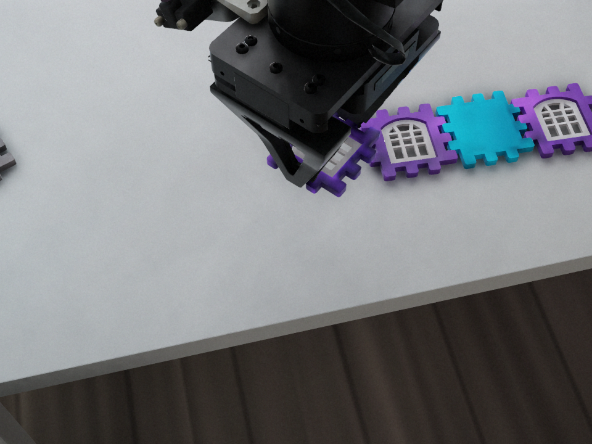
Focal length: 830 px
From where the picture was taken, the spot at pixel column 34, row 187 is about 501 millimetres away.
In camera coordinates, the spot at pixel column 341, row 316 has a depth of 464 millimetres.
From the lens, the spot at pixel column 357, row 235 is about 483 millimetres away.
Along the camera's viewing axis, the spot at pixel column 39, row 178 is 504 millimetres out.
